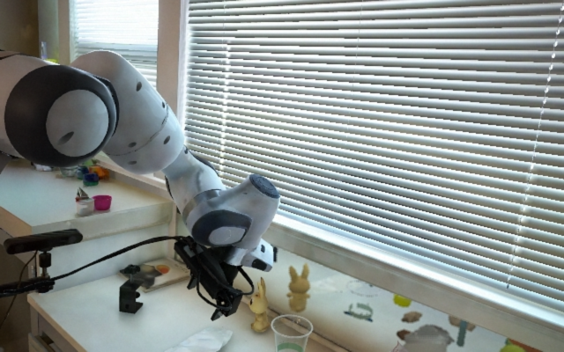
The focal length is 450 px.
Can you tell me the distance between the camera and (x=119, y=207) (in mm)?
1431

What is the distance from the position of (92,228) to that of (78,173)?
483 millimetres

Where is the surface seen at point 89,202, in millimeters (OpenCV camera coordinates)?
(-561, 78, 1326)

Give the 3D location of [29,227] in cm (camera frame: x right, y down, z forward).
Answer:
(-67.7, 13.8, 121.9)

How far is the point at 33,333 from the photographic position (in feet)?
4.431

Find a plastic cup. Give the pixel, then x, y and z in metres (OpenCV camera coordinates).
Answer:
(285,329), at (0.009, 0.361, 1.067)

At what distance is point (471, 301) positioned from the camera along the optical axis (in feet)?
2.854

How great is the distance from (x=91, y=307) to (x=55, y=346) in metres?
0.185

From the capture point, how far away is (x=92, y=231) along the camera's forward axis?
1.341m

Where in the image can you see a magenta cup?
(100,201)

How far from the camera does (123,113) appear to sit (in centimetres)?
55.3

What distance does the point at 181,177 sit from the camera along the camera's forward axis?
0.835m

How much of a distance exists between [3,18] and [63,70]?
2001 mm

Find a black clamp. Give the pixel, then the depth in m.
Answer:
[127,305], 1.257 m

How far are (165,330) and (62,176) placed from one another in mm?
929

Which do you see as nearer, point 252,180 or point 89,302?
point 252,180

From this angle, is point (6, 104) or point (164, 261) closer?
point (6, 104)

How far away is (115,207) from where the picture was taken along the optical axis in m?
1.429

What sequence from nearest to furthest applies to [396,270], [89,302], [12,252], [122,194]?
1. [396,270]
2. [12,252]
3. [89,302]
4. [122,194]

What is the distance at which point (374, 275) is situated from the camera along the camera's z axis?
104.0cm

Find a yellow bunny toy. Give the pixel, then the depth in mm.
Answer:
[259,303], 1164 mm
